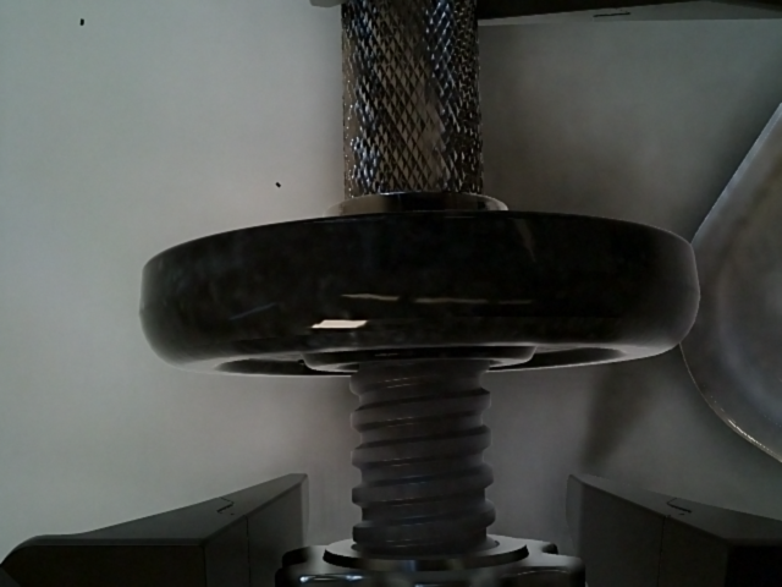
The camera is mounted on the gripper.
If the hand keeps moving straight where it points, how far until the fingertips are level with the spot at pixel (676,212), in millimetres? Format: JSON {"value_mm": 20}
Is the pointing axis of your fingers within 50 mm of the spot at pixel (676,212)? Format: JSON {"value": false}
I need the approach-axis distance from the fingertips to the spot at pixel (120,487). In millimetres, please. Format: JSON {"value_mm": 17}
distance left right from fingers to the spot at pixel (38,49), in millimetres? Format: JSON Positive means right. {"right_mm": -95}
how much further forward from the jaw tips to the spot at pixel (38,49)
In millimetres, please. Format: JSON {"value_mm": 48}
